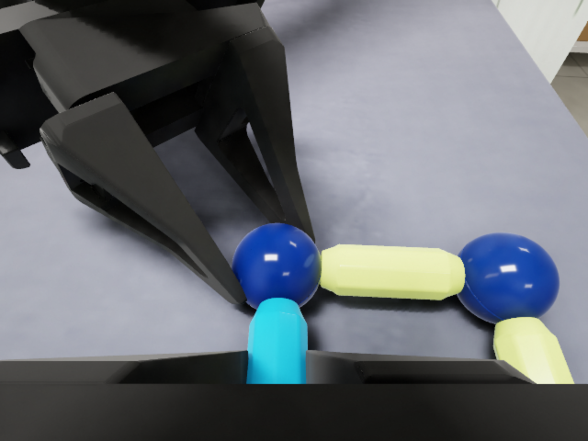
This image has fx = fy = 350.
Q1. Out of pixel (544, 223) and the dark blue ball seen at (488, 290), which one is the farther away?
A1. pixel (544, 223)

Q2. Could you tell me how far apart the yellow stick seen at (394, 263) and the dark blue ball seen at (488, 290) really are? Use m. Roughly is fine. Digits only.
A2. 0.03

Q3. How long would a straight line from pixel (224, 113) to pixel (377, 47) be? Use m. Roughly is fine. Digits only.
A3. 0.21

